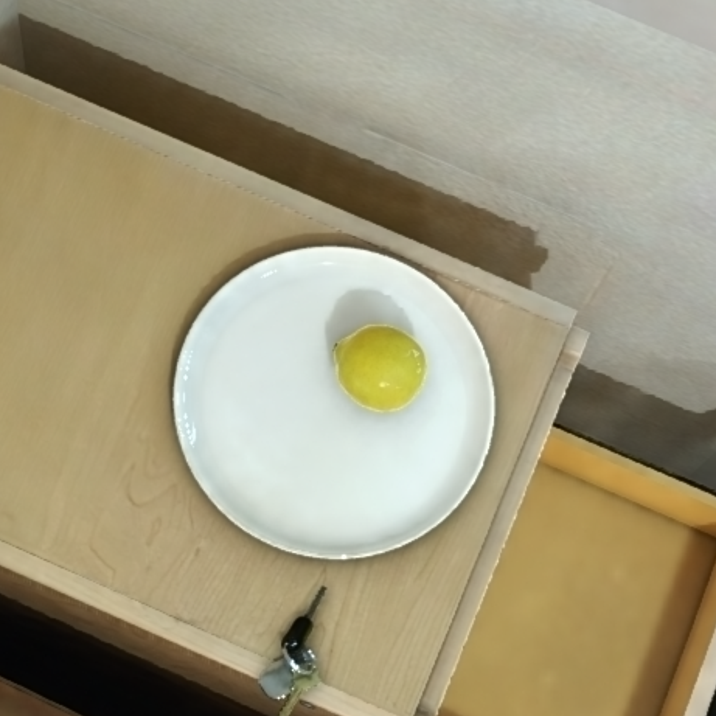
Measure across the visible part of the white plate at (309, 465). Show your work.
Real size ≈ 26.5 cm
Opposite edges: (174, 403), (493, 403)
Size in pixels = 493 - 174 = 319 px
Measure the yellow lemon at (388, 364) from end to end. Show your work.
Real size ≈ 7.3 cm
Opposite edges: (341, 388), (422, 348)
Size in pixels = sqrt((422 - 341)^2 + (388 - 348)^2) = 90 px
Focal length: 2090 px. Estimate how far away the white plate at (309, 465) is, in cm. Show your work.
Distance from the camera = focal length * real size / size in pixels = 2090 * 26.5 / 319 = 173.6 cm
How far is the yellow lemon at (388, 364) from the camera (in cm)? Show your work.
Distance from the camera = focal length * real size / size in pixels = 2090 * 7.3 / 90 = 169.5 cm
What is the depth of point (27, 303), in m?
1.75
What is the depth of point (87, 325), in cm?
174.7
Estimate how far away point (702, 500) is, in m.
1.98
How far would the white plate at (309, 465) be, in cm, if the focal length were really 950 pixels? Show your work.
Distance from the camera = focal length * real size / size in pixels = 950 * 26.5 / 319 = 78.9 cm
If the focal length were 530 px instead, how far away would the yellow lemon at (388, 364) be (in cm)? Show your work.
Distance from the camera = focal length * real size / size in pixels = 530 * 7.3 / 90 = 43.0 cm
